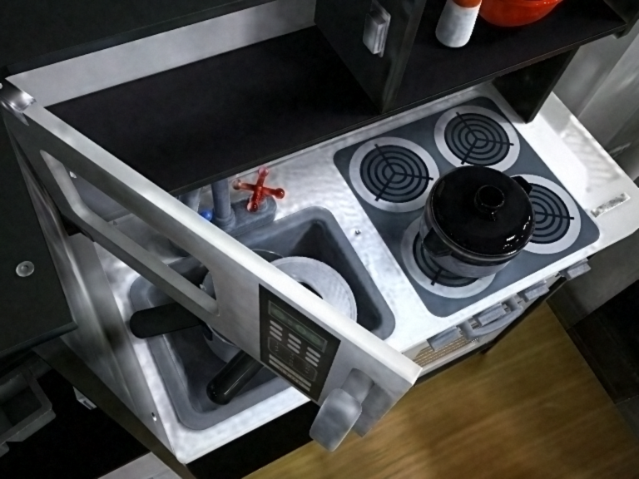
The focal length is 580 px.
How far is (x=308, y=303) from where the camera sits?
0.878 feet

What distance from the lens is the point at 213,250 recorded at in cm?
28.3

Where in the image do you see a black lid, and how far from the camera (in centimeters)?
(478, 225), 62.7 centimeters

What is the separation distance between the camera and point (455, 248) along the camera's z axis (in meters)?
0.628

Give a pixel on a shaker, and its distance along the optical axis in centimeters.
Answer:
(447, 31), 55.1 centimeters

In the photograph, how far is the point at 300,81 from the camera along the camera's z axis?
0.529 m

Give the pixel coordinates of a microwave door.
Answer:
(112,219)

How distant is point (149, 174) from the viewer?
0.468m

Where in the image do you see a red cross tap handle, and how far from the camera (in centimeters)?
(235, 185), 64.3 centimeters

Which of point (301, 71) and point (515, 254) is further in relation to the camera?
point (515, 254)

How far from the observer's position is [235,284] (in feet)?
0.993

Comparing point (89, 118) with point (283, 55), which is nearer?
point (89, 118)

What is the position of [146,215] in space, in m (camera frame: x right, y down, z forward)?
(-0.091, -0.013, 0.306)

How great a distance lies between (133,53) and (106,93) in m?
0.043

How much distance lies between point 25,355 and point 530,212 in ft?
1.739

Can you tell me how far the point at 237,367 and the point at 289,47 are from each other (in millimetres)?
315

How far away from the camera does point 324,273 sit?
651 millimetres

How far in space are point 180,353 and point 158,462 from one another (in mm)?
150

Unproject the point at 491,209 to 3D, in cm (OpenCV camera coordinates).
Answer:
(18.5, -3.2, 62.4)

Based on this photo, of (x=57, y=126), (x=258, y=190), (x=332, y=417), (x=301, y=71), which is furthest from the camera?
(x=258, y=190)

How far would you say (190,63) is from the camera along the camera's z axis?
0.529 meters
